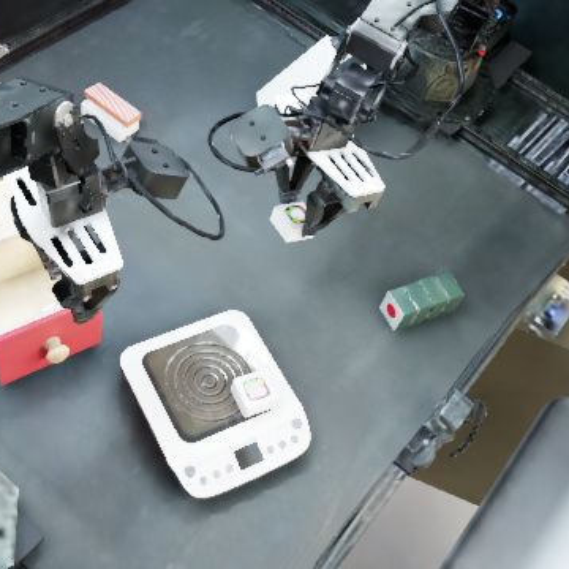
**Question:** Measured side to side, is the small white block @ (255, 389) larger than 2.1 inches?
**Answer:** no

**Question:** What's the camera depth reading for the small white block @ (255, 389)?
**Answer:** Its depth is about 33.9 inches.

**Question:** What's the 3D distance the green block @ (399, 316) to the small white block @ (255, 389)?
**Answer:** 8.6 inches or so.

